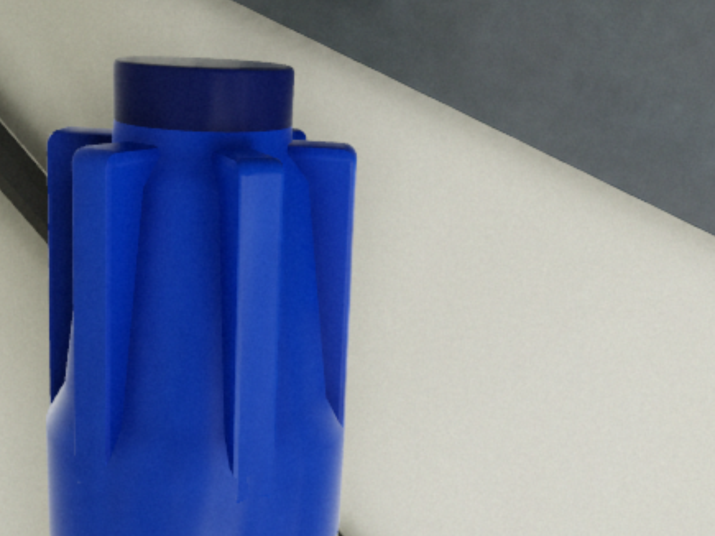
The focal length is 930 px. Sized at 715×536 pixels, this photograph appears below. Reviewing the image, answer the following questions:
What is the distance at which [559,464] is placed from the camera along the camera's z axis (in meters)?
0.110

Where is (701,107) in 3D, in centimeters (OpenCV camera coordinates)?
(3.4, -1.6, 9.4)

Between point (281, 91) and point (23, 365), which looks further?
point (23, 365)

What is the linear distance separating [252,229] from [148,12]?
51mm

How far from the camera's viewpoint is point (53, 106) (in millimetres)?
91

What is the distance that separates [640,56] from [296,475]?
6.0 cm

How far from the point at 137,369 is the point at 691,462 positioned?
8.3 cm

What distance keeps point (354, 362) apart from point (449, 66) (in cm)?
3.4

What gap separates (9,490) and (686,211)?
80mm

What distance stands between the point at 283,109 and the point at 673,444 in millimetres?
79

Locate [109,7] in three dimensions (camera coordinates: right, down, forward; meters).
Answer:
(-0.024, -0.025, 0.089)

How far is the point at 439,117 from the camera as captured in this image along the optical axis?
9.5 centimetres

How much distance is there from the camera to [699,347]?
0.350ft

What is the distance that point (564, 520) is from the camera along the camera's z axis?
11.2 cm

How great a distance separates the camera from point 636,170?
95mm

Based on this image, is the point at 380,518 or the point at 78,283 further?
the point at 380,518

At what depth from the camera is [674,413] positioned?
0.109 m

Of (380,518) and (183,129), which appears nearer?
(183,129)

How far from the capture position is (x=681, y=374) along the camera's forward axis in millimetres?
108

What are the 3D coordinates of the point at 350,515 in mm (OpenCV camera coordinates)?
(-1, 29, 109)

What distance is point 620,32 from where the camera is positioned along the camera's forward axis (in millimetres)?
91
